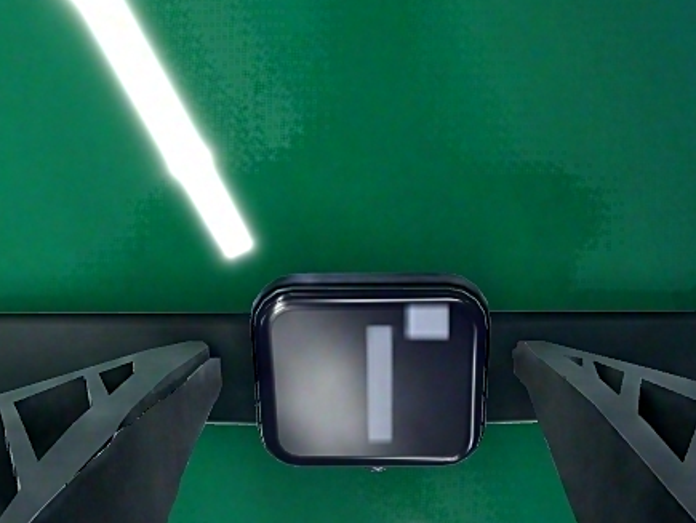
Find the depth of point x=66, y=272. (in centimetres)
Roughly 13.0 cm from the viewpoint.

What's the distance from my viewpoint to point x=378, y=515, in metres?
It's 0.143 m away.

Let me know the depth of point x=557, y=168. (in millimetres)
That's 121 mm.

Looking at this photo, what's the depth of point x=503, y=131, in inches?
I'd estimate 4.7 in.

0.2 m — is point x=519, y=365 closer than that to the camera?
Yes

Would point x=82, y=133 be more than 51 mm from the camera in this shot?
Yes

